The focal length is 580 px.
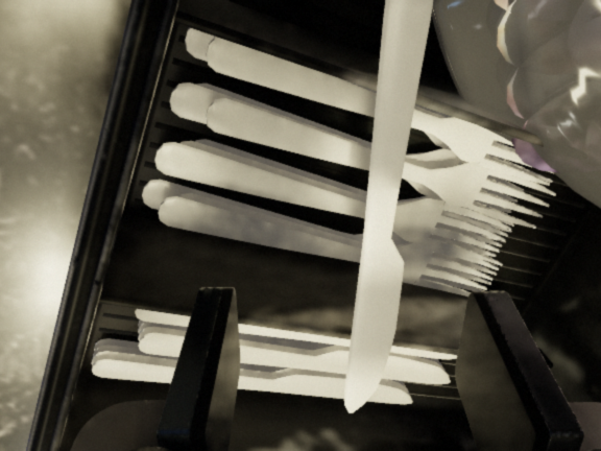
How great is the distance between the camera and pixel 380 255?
0.188 meters

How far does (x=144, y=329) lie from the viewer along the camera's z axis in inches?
9.42

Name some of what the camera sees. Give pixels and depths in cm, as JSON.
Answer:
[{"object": "disposable knife", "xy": [296, 360], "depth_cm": 26.3}, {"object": "white plastic utensil", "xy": [256, 233], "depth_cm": 22.4}]

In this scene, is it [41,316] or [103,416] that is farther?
[41,316]

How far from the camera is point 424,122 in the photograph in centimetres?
21.4

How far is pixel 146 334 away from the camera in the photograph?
23.6 cm

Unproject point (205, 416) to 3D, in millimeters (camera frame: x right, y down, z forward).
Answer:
(-13, 26, 78)

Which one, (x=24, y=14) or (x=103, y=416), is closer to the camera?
(x=103, y=416)

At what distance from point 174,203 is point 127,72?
0.091 metres

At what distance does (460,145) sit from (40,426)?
6.88 inches

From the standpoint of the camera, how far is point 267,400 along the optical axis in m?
0.283

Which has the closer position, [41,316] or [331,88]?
[331,88]

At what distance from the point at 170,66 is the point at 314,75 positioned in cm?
5.0

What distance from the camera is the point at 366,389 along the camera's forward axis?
0.219 meters

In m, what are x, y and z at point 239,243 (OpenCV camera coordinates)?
(-0.025, 0.007, 0.236)

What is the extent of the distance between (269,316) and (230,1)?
0.351 feet

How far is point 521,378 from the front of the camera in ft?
0.277

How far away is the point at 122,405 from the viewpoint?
8.6cm
